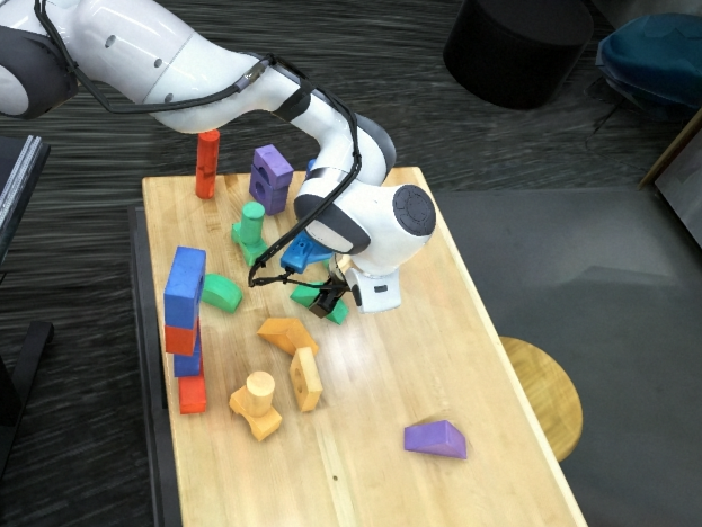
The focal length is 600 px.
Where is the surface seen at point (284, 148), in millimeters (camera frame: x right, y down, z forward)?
(-300, -522, 2716)

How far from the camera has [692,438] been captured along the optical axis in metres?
2.28

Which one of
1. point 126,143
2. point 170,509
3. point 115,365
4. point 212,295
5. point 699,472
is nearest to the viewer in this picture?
point 212,295

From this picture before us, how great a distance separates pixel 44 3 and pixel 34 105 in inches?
4.54

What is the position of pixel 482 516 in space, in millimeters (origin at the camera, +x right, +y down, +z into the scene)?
(200, 384, 910)

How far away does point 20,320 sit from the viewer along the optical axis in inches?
76.52

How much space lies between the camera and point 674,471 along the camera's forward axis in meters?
2.17

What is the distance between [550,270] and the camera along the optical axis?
2641 mm

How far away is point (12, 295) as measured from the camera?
1.99 meters

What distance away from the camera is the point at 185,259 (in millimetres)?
748

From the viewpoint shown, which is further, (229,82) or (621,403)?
(621,403)

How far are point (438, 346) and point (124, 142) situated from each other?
1.93 metres

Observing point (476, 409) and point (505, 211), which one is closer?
point (476, 409)

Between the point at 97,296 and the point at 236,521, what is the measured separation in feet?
4.73

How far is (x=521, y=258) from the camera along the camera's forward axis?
264.2 centimetres

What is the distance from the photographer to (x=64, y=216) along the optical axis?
2.22 m

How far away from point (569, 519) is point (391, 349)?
38.5 centimetres
